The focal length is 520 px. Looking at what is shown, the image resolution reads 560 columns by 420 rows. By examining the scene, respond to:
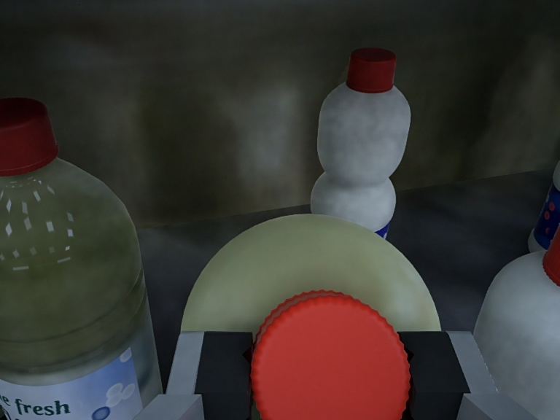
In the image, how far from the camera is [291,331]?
9.3 centimetres

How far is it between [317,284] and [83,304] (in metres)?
0.124

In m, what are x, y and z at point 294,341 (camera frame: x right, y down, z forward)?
(0.003, 0.024, 0.093)

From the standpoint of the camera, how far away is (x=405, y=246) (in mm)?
522

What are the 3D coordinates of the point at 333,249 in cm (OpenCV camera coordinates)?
(1.4, 1.0, 13.4)

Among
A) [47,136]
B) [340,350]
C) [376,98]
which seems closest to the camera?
[340,350]

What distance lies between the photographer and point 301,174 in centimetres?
56.9

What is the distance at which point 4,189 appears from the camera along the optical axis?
7.64 inches

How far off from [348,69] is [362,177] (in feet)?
0.250

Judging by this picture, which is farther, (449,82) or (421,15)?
(449,82)

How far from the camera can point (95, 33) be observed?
430mm

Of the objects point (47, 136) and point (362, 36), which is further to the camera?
point (362, 36)

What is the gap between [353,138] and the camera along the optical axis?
1.155 feet

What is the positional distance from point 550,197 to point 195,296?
42.8 centimetres

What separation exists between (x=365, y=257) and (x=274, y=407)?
0.054m

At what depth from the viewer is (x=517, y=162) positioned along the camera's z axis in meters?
0.649

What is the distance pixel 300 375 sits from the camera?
0.092m
